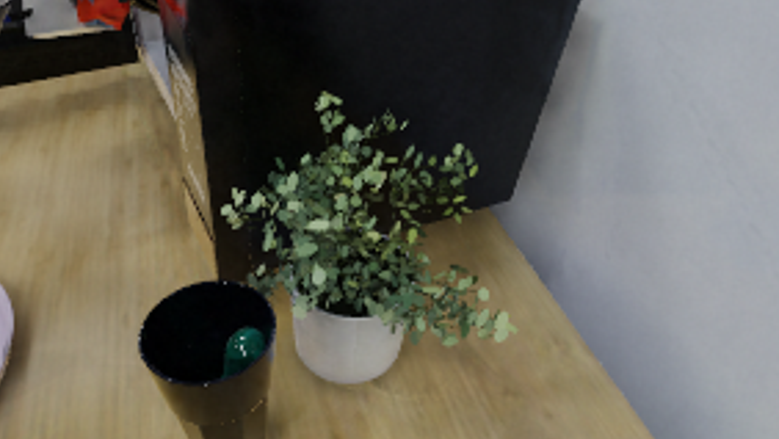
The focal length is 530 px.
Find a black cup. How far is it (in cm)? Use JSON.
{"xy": [186, 376], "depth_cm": 36.6}
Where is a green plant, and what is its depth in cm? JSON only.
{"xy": [343, 318], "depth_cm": 38.4}
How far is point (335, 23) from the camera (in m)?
0.370
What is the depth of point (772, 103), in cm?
37.2
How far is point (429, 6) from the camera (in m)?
0.401
